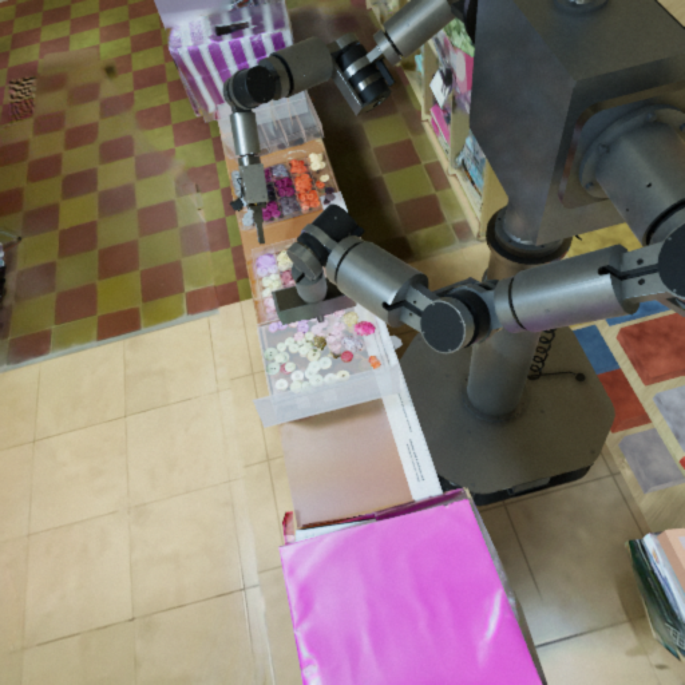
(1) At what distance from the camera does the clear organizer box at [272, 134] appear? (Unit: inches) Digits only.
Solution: 58.0
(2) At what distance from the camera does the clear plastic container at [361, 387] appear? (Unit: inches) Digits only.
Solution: 36.4
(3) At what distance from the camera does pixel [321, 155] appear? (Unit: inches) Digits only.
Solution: 57.4
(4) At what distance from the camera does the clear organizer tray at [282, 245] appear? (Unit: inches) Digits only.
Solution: 51.4
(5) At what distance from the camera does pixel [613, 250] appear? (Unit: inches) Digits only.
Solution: 25.9
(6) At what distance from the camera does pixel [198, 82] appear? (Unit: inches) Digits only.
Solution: 58.6
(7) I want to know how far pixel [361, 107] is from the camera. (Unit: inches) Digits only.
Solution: 47.7
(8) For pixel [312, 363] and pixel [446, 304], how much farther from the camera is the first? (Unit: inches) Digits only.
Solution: 15.0
